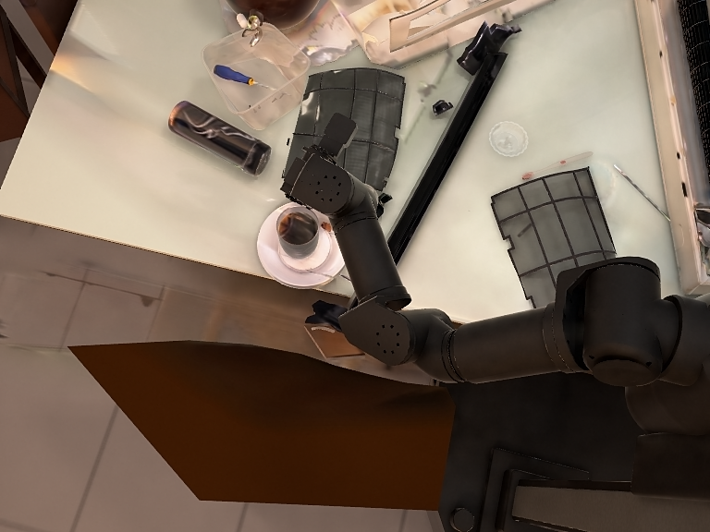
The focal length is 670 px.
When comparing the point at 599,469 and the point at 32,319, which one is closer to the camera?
the point at 599,469

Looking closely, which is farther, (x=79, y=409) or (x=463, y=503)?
(x=79, y=409)

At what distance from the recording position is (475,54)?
146.7 cm

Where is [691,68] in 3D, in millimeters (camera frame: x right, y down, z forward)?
(741, -435, 1481)

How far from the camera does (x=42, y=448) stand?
1.953 m

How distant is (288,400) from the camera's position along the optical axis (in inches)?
60.84

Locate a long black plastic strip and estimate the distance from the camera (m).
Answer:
[477,57], 1.475 m

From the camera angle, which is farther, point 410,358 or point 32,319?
point 32,319

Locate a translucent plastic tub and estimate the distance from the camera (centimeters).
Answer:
[241,54], 148.3 centimeters

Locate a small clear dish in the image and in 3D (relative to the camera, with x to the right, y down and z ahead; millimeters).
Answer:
(502, 132), at (324, -293, 1475)

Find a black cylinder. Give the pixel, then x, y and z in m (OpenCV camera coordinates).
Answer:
(233, 150), at (-0.246, -0.235, 1.359)

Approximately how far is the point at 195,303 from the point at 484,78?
1.134m

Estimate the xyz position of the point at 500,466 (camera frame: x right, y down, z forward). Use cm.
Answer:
(36.7, 50.6, 169.1)

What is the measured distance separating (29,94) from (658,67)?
1.966m

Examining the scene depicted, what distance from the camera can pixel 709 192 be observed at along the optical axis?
4.645 ft

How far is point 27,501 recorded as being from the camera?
190.9 cm

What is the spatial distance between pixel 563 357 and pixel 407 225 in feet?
1.993

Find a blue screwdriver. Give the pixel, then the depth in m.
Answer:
[234,76], 1.460 m

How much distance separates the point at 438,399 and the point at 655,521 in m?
0.683

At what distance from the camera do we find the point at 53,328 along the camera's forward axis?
2.059 m

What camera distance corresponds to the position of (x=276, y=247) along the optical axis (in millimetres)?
1372

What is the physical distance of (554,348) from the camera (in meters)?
0.817

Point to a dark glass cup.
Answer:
(299, 235)
